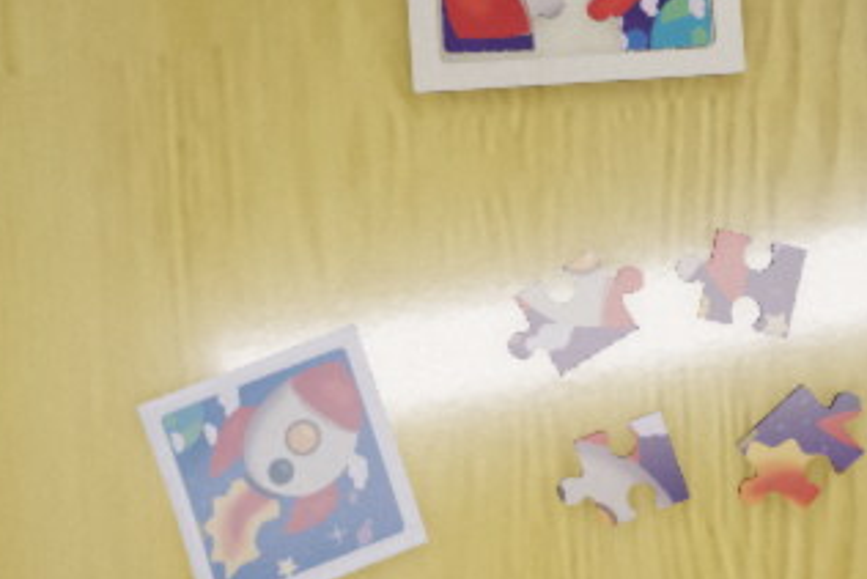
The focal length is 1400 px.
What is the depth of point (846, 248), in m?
0.467
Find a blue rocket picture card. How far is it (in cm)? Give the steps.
Position in the image: (256, 517)
Opposite edges: (176, 513), (393, 436)
Size in pixels = sqrt((393 - 176)^2 + (513 - 436)^2) = 230 px
True size ≈ 7.5 cm
Depth = focal length * true size / size in pixels = 1400 * 7.5 / 230 = 45.7 cm
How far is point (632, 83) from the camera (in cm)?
46.9
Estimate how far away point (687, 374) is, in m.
0.464
